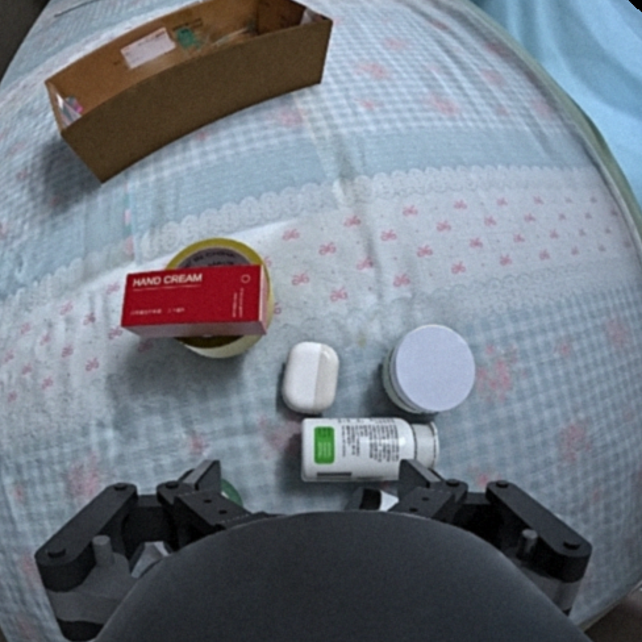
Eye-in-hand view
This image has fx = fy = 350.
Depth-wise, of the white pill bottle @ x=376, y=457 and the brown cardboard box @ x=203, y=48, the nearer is the white pill bottle.
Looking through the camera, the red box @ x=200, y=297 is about 22.1 cm away.
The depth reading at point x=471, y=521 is 10.1 cm.
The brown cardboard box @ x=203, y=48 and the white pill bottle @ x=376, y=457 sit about 54.8 cm from each other.
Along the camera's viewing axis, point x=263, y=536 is 3.2 cm out.
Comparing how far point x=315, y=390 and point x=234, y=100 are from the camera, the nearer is point x=315, y=390.
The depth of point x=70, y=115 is 28.3 cm.
